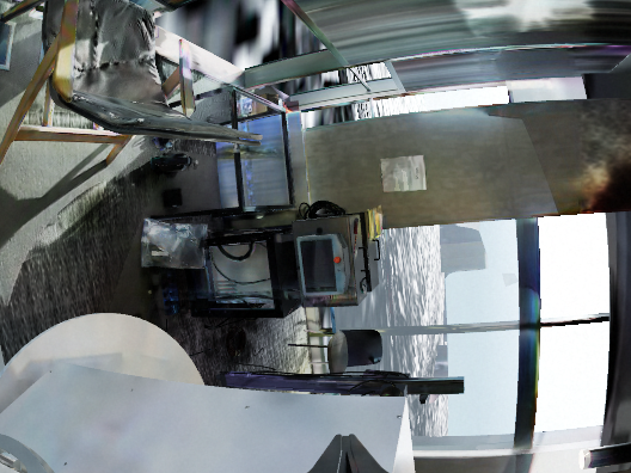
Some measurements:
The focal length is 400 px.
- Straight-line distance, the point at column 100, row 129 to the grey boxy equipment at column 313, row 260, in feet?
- 4 ft
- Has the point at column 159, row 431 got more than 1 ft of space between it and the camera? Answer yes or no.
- yes
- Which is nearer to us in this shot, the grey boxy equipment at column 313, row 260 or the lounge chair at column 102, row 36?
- the lounge chair
